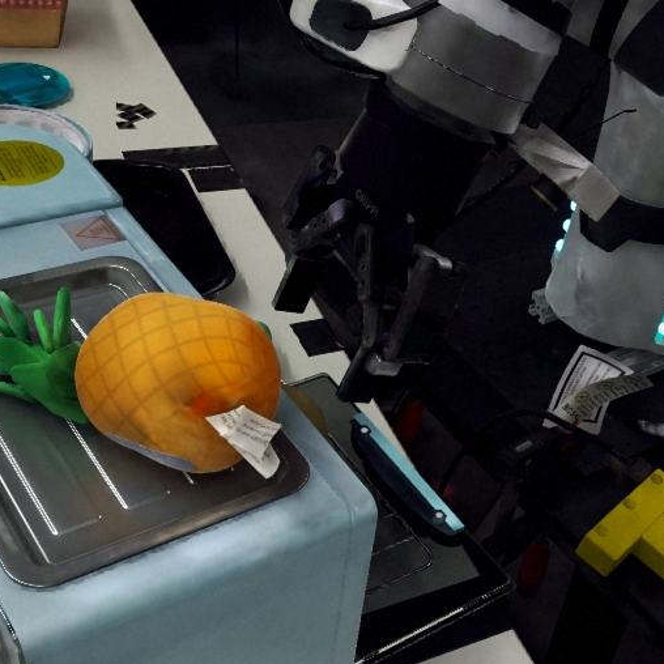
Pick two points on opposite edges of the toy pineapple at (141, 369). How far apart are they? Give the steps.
True size ≈ 7.8 cm
Opposite edges: (113, 440), (172, 293)
Apparent size = sqrt((172 - 113)^2 + (440 - 293)^2) = 158 px
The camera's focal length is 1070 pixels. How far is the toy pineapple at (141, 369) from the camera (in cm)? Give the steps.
Depth = focal length * true size / apparent size = 1070 * 7.8 / 158 = 52.8 cm
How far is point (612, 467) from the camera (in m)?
0.898
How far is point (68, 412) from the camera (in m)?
0.543
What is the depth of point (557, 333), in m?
1.081
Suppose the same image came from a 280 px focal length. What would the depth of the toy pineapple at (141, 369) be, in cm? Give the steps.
Depth = focal length * true size / apparent size = 280 * 7.8 / 158 = 13.8 cm
